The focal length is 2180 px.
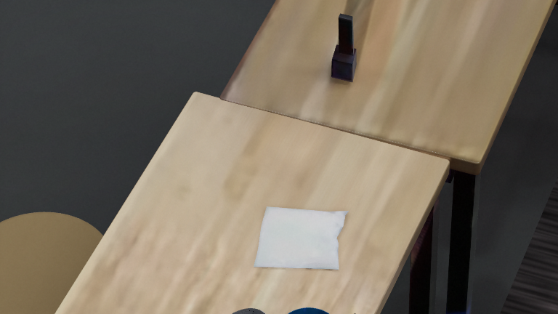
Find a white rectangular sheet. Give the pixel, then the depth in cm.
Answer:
(305,242), 449.3 cm

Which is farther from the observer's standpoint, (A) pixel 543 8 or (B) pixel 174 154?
(A) pixel 543 8

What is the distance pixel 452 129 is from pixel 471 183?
0.409ft

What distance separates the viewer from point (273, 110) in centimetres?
477.0

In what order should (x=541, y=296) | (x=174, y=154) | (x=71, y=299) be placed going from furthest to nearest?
(x=541, y=296)
(x=174, y=154)
(x=71, y=299)

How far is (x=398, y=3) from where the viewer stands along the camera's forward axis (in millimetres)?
5013

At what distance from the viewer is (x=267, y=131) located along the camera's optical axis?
4.728 meters

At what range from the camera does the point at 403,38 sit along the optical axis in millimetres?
4926

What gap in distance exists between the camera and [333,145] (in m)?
4.696

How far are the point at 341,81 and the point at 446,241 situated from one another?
113.7 cm

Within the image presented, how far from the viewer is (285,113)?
4761 millimetres

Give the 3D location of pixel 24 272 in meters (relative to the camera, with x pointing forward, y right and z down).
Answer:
(4.870, -0.568, 0.257)

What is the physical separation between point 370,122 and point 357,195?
0.217 m

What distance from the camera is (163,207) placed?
4.574 metres

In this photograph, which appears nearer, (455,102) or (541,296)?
(455,102)

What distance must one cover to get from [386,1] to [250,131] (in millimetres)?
518

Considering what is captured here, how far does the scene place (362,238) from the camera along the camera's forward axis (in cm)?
450.2

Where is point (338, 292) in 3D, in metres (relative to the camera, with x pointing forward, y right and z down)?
(4.398, 0.119, 0.273)
